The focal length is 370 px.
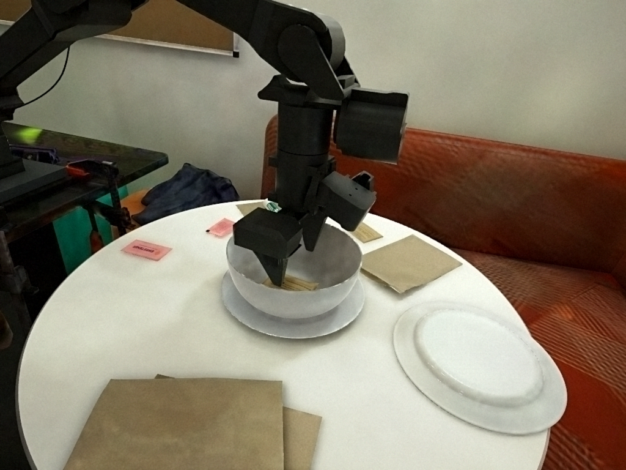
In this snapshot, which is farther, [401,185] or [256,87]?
[256,87]

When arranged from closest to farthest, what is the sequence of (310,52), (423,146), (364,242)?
(310,52) < (364,242) < (423,146)

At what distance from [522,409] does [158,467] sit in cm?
33.7

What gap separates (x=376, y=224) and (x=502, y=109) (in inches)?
30.69

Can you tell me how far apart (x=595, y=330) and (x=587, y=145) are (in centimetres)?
60.6

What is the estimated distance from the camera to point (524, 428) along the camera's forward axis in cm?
34.7

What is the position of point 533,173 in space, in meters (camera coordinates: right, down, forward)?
(0.642, -0.178, 1.061)

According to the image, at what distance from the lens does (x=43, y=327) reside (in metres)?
0.399

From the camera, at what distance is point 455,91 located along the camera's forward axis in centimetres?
117.5

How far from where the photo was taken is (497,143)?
1.089m

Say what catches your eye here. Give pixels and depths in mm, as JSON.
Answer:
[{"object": "small tan sugar sachet", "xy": [367, 234], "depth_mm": 644}, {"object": "brown paper", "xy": [391, 270], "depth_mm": 558}, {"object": "white round plate", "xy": [481, 360], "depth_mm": 405}, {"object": "pink rectangular packet", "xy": [222, 227], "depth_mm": 617}]

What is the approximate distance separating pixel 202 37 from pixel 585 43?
3.943 ft

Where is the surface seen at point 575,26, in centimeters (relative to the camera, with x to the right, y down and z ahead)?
(73.8, -58.5, 102.6)

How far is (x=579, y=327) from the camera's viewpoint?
88.7cm

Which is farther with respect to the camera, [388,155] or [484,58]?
[484,58]

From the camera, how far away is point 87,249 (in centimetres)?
135.4

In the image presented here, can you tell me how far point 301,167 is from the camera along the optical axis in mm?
375

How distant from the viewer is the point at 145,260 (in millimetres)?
523
